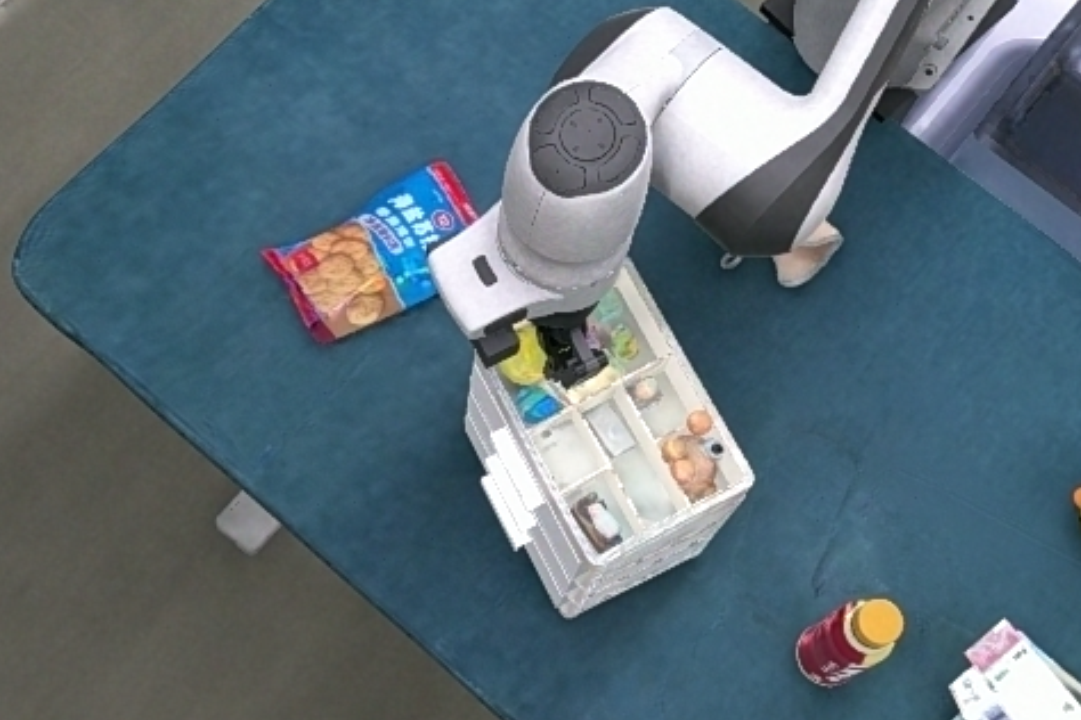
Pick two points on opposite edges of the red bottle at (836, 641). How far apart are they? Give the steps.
Real span ~ 4.9 cm
Edge pixels: (823, 621), (857, 671)
Span in pixels = sqrt((857 - 823)**2 + (671 - 621)**2) = 60 px
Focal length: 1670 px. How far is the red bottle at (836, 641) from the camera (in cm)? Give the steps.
Depth = focal length * real span / span in pixels = 1670 * 4.9 / 60 = 136.4 cm
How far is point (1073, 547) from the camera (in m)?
1.52
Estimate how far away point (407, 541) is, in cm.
149.0
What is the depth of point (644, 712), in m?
1.45
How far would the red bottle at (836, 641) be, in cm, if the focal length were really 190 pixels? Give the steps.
Depth = focal length * real span / span in pixels = 190 * 4.9 / 60 = 15.5 cm
